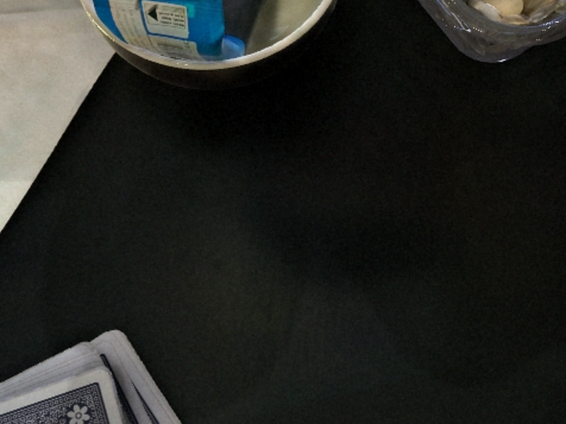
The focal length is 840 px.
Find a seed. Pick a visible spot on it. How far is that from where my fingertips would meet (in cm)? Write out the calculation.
Where the fingertips would meet: pixel (341, 365), depth ≈ 8.8 cm
Seed: pixel (508, 1), depth ≈ 36.7 cm
Ahead = object depth - fingertip depth = 36.7 - 8.8 = 27.9 cm
Right of the fingertips ≈ 8.6 cm
Down from the fingertips ≈ -9.9 cm
Distance = sqrt(ahead^2 + right^2 + down^2) = sqrt(27.9^2 + 8.6^2 + (-9.9)^2) = 30.8 cm
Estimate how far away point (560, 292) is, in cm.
36.7
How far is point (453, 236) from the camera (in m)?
0.38
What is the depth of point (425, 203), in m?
0.38
